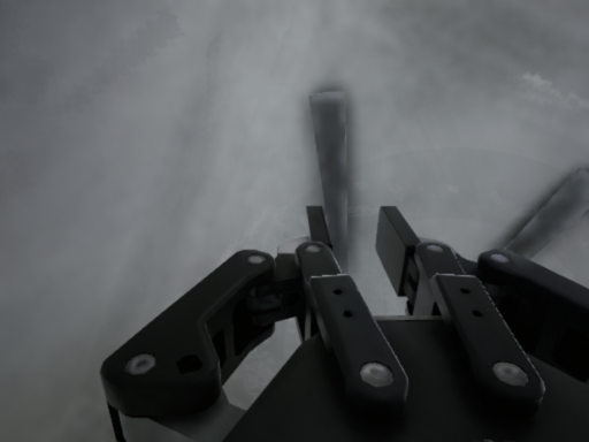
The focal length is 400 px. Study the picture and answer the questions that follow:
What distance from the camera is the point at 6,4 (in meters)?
0.080

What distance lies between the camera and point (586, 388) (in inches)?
3.20

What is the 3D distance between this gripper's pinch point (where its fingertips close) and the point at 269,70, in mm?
86

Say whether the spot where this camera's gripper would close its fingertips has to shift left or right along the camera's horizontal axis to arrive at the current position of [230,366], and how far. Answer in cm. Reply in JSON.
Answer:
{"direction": "left", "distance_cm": 4.2}

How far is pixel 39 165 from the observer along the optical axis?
10.9 cm

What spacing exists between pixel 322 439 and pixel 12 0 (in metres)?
0.104

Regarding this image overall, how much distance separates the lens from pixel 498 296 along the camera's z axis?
0.123 metres

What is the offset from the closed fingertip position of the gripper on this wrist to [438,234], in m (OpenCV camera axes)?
(0.057, 0.004, 0.047)

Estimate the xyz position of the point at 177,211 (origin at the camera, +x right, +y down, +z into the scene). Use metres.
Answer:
(-0.060, -0.005, 0.203)

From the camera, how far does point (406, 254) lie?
13.7 cm

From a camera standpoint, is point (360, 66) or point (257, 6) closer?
point (257, 6)

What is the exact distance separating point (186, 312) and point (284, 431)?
39 millimetres

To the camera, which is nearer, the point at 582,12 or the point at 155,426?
the point at 155,426

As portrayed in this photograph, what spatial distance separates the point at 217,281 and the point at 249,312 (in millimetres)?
20

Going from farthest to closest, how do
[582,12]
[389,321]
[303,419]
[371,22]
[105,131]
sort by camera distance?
[371,22] → [582,12] → [105,131] → [389,321] → [303,419]

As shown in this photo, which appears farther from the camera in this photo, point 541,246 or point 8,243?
point 541,246

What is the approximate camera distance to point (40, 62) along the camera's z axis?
0.307ft

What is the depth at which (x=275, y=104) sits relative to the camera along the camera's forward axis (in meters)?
0.203

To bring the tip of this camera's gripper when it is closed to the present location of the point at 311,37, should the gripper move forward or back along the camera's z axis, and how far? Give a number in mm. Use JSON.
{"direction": "forward", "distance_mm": 19}

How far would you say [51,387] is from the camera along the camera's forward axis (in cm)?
18.3

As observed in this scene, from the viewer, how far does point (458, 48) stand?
0.189 metres

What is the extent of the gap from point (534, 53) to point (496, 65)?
16mm

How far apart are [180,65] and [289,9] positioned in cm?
6.5

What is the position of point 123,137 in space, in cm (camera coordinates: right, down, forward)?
(-6.0, -2.9, 13.9)

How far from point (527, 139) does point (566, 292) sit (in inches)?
4.69

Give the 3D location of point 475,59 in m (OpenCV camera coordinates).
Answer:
(0.086, -0.077, 0.190)

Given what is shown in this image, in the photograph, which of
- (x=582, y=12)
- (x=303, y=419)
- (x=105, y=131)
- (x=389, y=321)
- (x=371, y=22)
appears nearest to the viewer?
(x=303, y=419)
